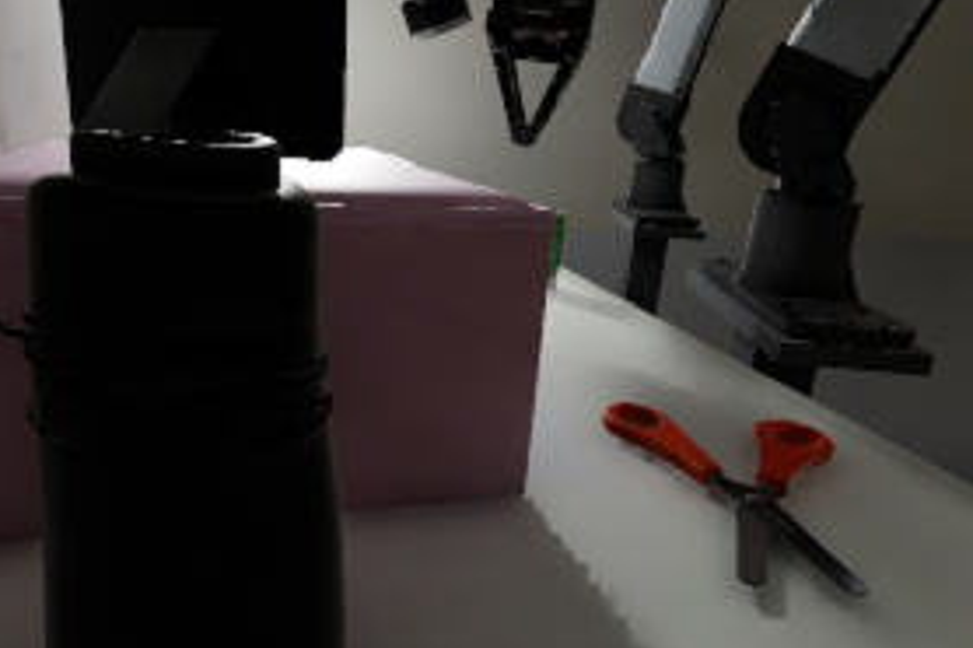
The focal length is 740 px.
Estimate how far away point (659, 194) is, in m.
0.892
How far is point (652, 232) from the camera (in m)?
0.835
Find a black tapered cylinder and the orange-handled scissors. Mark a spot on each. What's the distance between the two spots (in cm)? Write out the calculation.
Black tapered cylinder: pixel (145, 302), depth ~ 10.3 cm
Orange-handled scissors: pixel (754, 502), depth ~ 24.3 cm
Offset across the image ~ 15.8 cm
Depth offset = 24.3 - 10.3 = 14.0 cm
Straight-line distance = sqrt(offset across the image**2 + depth offset**2) = sqrt(15.8**2 + 14.0**2) = 21.1 cm
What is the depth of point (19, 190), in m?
0.184
